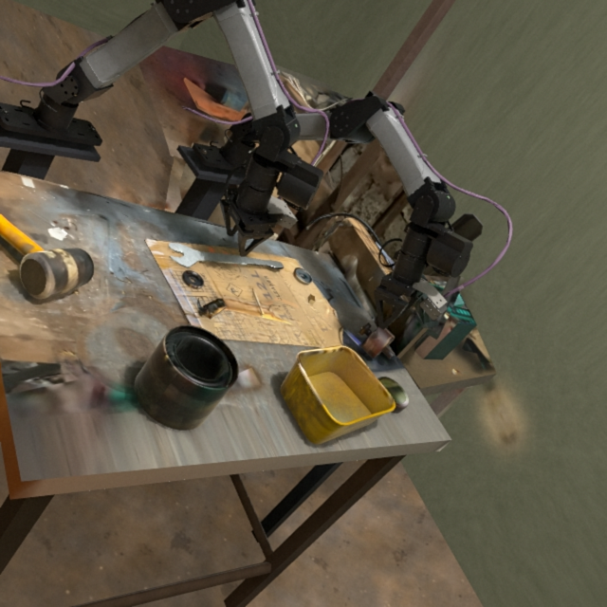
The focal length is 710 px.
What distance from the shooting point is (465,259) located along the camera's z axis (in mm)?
1316

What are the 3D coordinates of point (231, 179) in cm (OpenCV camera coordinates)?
(-16.8, -29.0, 166.2)

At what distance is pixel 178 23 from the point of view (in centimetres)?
114.9

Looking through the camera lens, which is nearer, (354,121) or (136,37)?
(136,37)

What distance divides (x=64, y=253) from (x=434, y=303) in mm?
683

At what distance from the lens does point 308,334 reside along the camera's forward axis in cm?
138.4

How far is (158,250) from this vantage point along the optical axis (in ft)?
4.249

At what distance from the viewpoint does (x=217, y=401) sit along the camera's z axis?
1.003m

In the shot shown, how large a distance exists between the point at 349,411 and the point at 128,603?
591 mm

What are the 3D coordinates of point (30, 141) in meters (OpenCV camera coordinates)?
(-0.499, -0.296, 1.296)

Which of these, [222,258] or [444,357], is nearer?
[222,258]

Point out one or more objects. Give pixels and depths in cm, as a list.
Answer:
- yellow tray [349, 396]: 130.7 cm
- reddish-brown cylinder [377, 345]: 142.5 cm
- black rubber mallet [60, 266]: 101.4 cm
- black hollow cylinder [183, 358]: 104.7 cm
- steel open-end wrench [183, 249]: 133.2 cm
- small dark block [215, 303]: 126.6 cm

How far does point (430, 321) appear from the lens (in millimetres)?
1513

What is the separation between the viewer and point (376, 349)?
1427 millimetres

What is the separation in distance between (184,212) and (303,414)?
765mm

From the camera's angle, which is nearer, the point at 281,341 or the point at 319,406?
the point at 319,406

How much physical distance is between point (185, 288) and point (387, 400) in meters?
0.417

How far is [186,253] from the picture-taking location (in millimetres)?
1328
